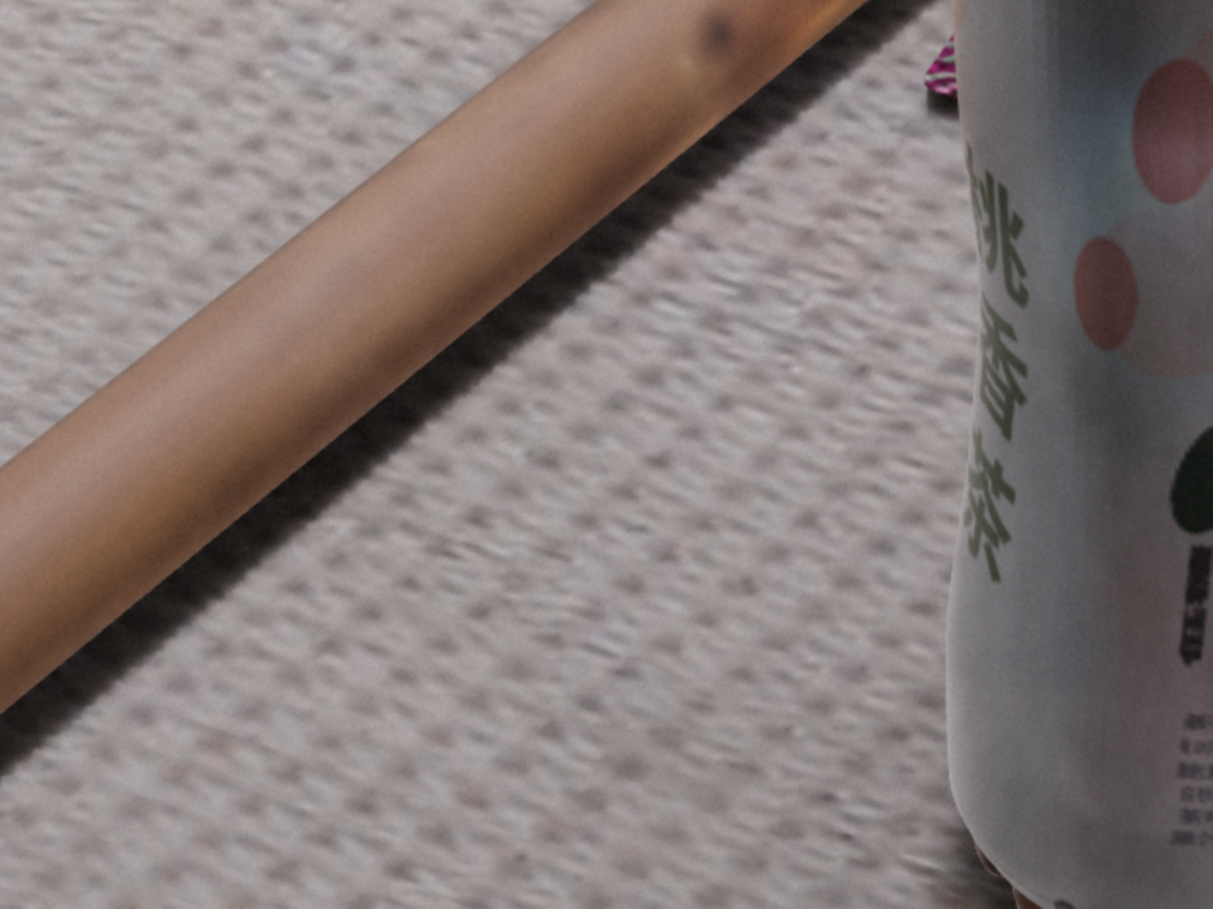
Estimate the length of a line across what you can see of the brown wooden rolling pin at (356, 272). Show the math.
True span ≈ 2.4 cm
Endpoints: (313, 219), (428, 362)
Span in the image = √((428 - 313)² + (362 - 219)²) = 184 px
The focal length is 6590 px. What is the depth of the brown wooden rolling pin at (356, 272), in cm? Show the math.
Distance from the camera = focal length × true span / span in the image = 6590 × 2.4 / 184 = 86.0 cm
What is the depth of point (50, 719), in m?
0.829
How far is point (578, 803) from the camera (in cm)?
81.0
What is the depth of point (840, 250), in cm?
90.4
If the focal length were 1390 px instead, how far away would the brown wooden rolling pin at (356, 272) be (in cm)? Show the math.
Distance from the camera = focal length × true span / span in the image = 1390 × 2.4 / 184 = 18.1 cm
